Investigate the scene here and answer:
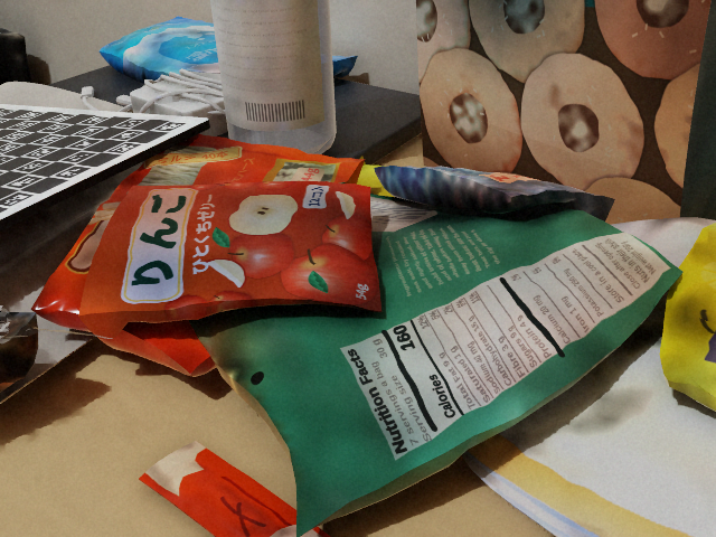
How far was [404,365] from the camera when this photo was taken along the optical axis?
0.314 metres

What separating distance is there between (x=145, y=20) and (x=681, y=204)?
717 millimetres

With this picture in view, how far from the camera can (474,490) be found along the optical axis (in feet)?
0.986

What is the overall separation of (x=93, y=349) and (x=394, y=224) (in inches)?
6.76

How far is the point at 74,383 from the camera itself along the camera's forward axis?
1.199 ft

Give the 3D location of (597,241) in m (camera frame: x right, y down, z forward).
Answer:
(0.111, -0.013, 0.343)

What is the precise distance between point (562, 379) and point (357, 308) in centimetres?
9.2

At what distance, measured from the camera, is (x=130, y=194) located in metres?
0.407

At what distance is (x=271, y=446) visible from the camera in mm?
325

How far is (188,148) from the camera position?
0.485 metres

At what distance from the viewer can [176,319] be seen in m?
0.343

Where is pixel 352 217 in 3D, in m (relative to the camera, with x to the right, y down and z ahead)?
(-0.003, -0.026, 0.377)

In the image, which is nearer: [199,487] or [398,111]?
[199,487]

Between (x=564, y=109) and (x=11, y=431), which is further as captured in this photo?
(x=564, y=109)

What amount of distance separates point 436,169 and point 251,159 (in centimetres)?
13.2

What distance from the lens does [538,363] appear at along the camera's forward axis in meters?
0.308

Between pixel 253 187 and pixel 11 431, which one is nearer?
pixel 11 431
